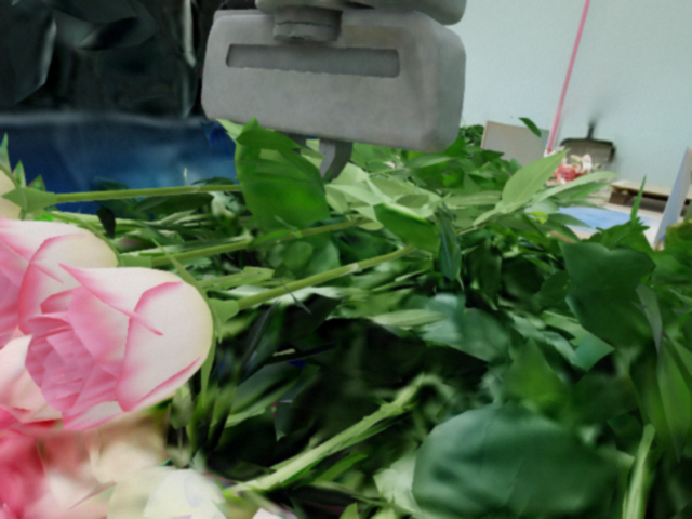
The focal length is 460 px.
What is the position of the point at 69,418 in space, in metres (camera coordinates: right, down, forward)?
(-0.071, 0.041, 0.120)

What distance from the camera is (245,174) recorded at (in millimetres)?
260

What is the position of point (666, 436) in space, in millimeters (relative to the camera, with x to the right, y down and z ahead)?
(109, 60, 158)

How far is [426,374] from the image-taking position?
0.235 m

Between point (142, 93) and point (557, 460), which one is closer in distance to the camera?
point (557, 460)

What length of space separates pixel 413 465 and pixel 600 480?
0.067 m

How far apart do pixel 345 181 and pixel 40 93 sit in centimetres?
21.2

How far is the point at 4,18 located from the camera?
0.283 meters

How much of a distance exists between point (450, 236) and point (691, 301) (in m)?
0.160

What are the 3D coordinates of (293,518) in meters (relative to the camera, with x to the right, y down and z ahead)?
(-0.016, 0.077, 0.139)

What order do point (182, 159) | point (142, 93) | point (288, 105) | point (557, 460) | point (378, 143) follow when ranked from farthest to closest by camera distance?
point (182, 159), point (142, 93), point (288, 105), point (378, 143), point (557, 460)

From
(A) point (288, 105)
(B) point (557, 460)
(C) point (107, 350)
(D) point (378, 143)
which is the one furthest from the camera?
(A) point (288, 105)

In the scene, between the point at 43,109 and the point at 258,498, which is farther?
the point at 43,109

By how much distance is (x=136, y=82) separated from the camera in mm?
360

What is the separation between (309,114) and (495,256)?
0.163m

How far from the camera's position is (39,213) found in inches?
8.64

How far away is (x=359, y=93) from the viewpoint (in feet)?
0.924

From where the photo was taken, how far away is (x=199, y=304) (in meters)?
0.131

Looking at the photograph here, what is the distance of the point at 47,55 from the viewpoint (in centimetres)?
30.1

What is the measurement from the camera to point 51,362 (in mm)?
118

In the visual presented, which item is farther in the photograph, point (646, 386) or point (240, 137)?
point (240, 137)

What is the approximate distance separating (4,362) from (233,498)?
7.9cm

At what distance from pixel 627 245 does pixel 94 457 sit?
45.7cm
